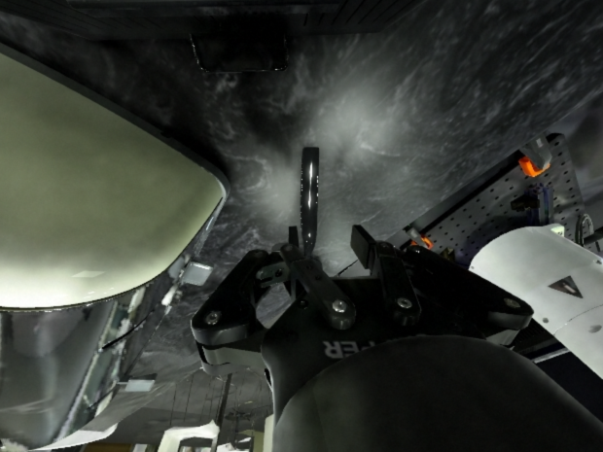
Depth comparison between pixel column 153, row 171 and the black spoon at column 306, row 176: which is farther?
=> I think the black spoon at column 306, row 176.
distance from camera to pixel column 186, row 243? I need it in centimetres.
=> That's 13.3 centimetres.
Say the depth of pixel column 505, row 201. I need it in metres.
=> Approximately 0.371 metres.
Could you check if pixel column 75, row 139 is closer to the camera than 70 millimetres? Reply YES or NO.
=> NO
